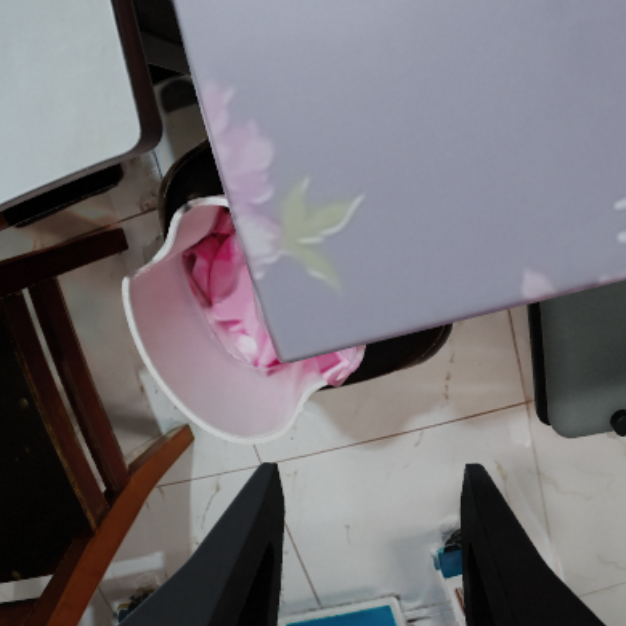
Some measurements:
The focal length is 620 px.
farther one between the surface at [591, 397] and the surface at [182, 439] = surface at [182, 439]
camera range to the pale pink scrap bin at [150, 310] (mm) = 474
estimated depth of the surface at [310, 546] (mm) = 1313
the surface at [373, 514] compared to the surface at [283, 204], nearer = surface at [283, 204]
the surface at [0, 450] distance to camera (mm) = 802
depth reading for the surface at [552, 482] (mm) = 1210
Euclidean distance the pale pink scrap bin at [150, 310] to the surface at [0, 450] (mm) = 499
